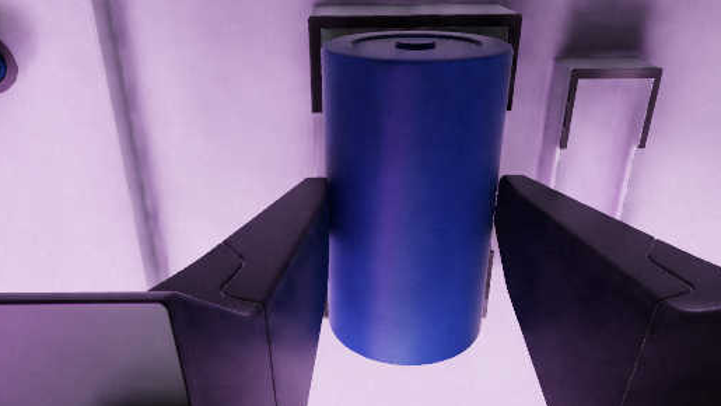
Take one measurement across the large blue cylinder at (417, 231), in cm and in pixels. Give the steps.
True size ≈ 6.1 cm
Opposite edges: (417, 31), (417, 365)
Size in the image = 365 - 31 = 334 px
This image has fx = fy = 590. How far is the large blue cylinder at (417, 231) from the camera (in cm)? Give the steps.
Depth = focal length * true size / size in the image = 590 * 6.1 / 334 = 10.8 cm
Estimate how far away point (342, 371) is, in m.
0.170
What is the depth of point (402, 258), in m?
0.104
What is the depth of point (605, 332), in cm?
7.3
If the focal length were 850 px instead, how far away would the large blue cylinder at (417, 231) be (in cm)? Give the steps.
Depth = focal length * true size / size in the image = 850 * 6.1 / 334 = 15.5 cm
